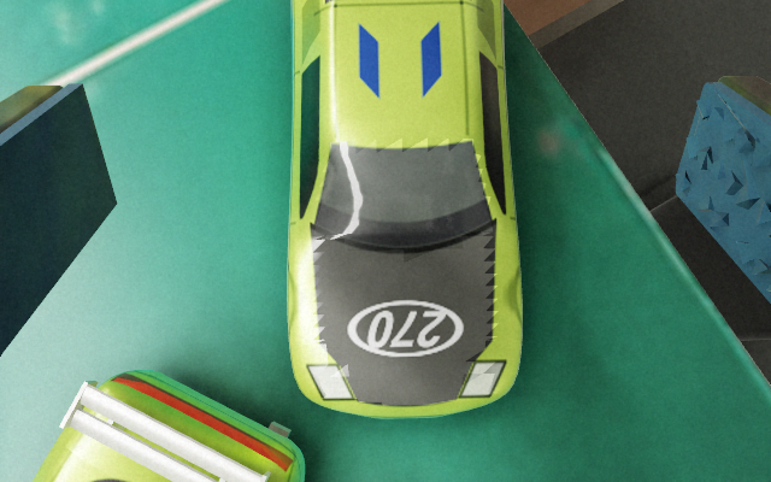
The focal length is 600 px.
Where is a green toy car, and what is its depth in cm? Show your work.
Position in the image: (396, 180)
Endpoints: (289, 209), (515, 209)
Apparent span = 515 - 289 = 226 px
Physical span ≈ 5.2 cm
Depth = focal length * physical span / apparent span = 600 * 5.2 / 226 = 13.8 cm
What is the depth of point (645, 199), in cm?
62.3
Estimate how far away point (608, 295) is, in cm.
16.0
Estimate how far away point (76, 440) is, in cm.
12.6
